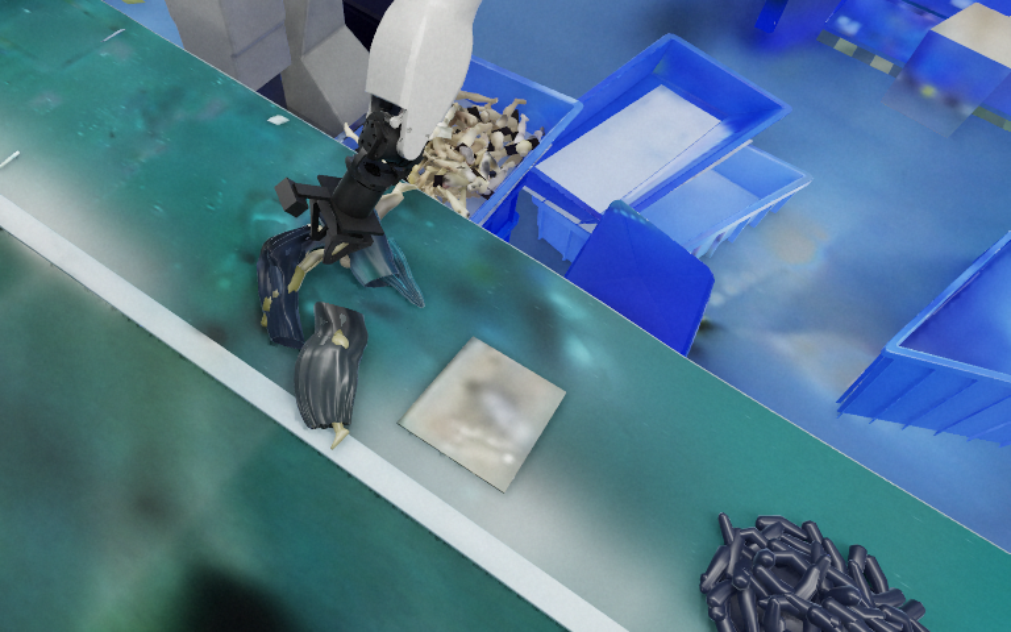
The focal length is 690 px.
What is the depth value of the doll at x=277, y=282?
[1] 663.3 cm
[2] 184.7 cm
[3] 350.1 cm
[4] 97.5 cm
-> [4] 97.5 cm
6.7 cm wide hole, the flat square board at x=506, y=402 pass or not
[1] Yes
[2] No
-> [2] No
